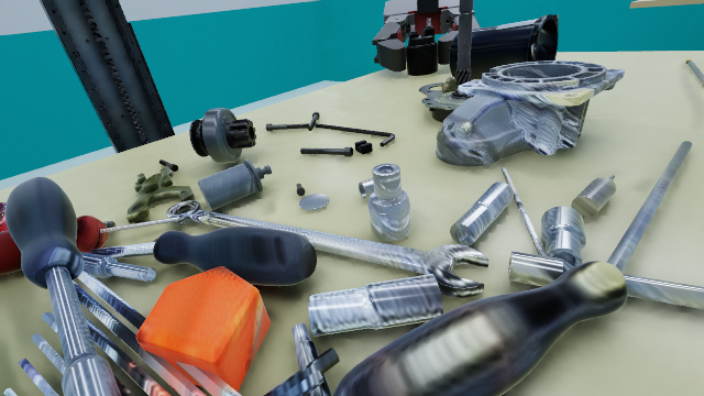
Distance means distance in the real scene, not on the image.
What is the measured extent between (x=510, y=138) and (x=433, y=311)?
0.552ft

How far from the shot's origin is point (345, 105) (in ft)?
1.478

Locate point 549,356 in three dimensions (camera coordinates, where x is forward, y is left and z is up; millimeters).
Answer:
(115, -68, -55)

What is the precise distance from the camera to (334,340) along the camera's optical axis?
13.1cm

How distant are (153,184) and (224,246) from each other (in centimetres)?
14.7

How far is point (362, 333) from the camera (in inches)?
5.19

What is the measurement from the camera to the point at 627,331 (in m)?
0.119

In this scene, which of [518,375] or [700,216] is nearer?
[518,375]

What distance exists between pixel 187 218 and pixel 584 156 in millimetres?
279

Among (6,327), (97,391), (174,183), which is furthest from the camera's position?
(174,183)

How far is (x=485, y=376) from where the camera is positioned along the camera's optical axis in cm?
9.2

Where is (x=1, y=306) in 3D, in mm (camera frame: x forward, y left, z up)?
(174, 182, -56)

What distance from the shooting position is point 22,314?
0.546 feet

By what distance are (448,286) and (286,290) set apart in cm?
7.4

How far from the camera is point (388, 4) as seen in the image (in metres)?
0.724

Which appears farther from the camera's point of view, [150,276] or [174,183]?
[174,183]

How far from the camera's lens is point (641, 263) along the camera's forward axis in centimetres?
14.6
